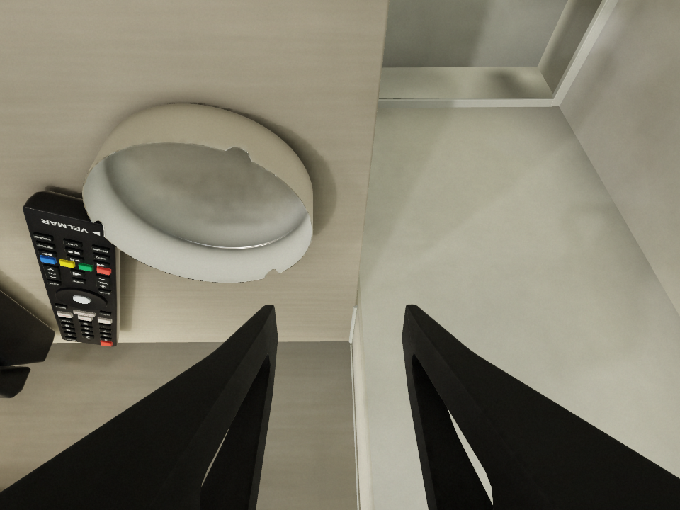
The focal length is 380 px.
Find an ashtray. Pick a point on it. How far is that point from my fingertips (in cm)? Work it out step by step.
Where the fingertips would meet: pixel (340, 320), depth ≈ 11.7 cm
Ashtray: pixel (224, 213), depth ≈ 23.2 cm
Ahead = object depth − fingertip depth = 23.2 − 11.7 = 11.5 cm
Right of the fingertips ≈ -6.8 cm
Down from the fingertips ≈ -4.5 cm
Total distance = √(ahead² + right² + down²) = √(11.5² + (-6.8)² + (-4.5)²) = 14.1 cm
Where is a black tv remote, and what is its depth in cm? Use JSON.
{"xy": [84, 280], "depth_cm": 26.2}
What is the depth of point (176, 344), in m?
0.409
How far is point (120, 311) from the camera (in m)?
0.347
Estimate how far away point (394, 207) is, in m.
0.405
